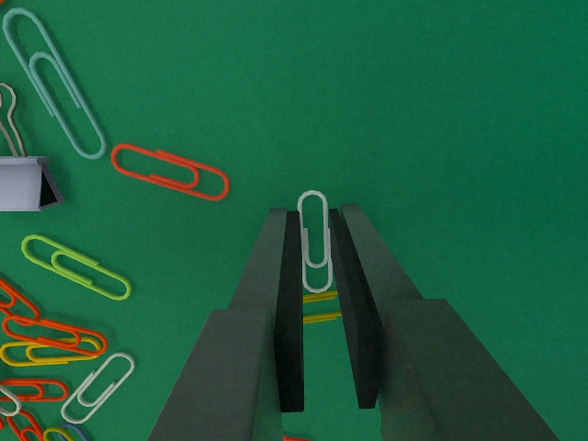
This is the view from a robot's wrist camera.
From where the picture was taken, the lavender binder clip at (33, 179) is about seven centimetres away.
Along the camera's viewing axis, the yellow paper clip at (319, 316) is nine centimetres out.
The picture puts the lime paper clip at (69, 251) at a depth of eight centimetres.
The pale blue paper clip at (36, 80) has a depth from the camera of seven centimetres.
